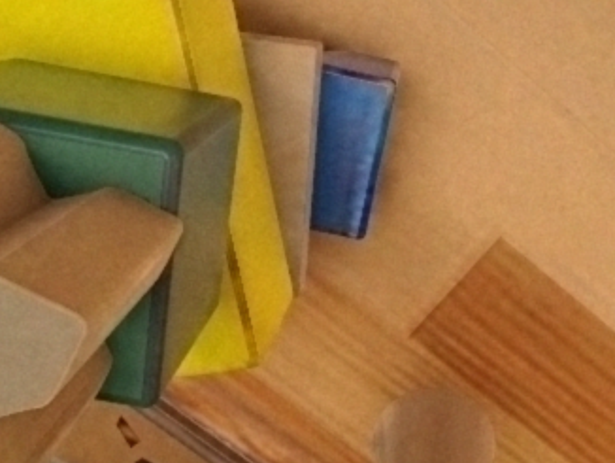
- In three-dimensional space, how far apart are the wooden square plate at <293, 68> and pixel <421, 409> (mm)?
- Best guess: 65 millimetres.
- What's the depth to the blue block at <349, 157> (mm)?
- Somewhere near 151 millimetres.
- Which one is deeper in the image, pixel <482, 320> or the wooden square plate at <293, 68>?
- It's pixel <482, 320>.
- I need to know which is nearer the camera, pixel <246, 407> or pixel <421, 409>.
- Pixel <421, 409>, it seems.
- camera distance: pixel <570, 48> less than pixel <282, 299>?
- no
- If I'm looking through this camera, how far away is pixel <378, 327> (mm)?
- 191 millimetres or so.
